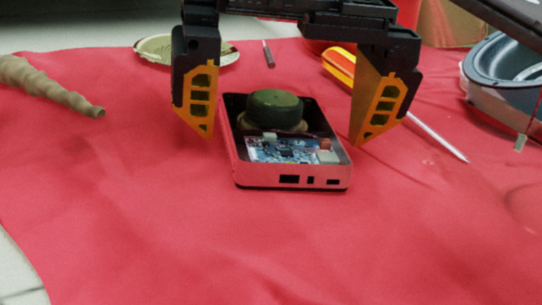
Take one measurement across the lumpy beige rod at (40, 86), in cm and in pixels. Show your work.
Actual span ≈ 1.8 cm
Edges: (35, 97), (46, 73)
Span in the image = sqrt((46 - 35)^2 + (97 - 73)^2) = 26 px
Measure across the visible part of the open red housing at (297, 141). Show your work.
Actual span ≈ 7.2 cm
Edges: (224, 140), (341, 143)
Span in the image = sqrt((341 - 224)^2 + (143 - 140)^2) = 117 px
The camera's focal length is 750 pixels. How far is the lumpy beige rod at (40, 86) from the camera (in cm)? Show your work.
Depth = focal length * actual span / span in the image = 750 * 1.8 / 26 = 51.9 cm
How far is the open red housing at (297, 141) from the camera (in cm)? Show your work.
Depth = focal length * actual span / span in the image = 750 * 7.2 / 117 = 46.2 cm
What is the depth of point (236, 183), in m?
0.426
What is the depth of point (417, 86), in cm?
45.3
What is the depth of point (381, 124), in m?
0.475
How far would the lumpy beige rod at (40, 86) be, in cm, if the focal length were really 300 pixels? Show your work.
Depth = focal length * actual span / span in the image = 300 * 1.8 / 26 = 20.8 cm
